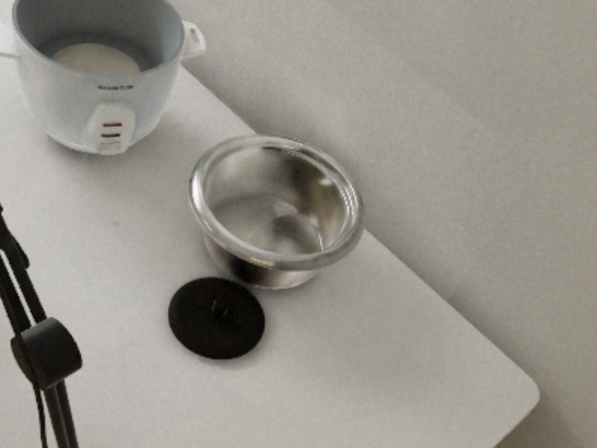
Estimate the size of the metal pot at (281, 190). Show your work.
Real span ~ 20.8 cm
Opposite edges: (204, 241), (345, 170)
Span in pixels = sqrt((345 - 204)**2 + (241 - 170)**2) = 158 px
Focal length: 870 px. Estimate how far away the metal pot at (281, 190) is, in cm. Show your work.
Depth = focal length * real span / span in pixels = 870 * 20.8 / 158 = 114.5 cm
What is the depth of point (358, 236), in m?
1.08
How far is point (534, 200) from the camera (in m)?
1.01
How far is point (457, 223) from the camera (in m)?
1.11
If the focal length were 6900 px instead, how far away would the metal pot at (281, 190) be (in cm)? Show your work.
Depth = focal length * real span / span in pixels = 6900 * 20.8 / 158 = 908.4 cm
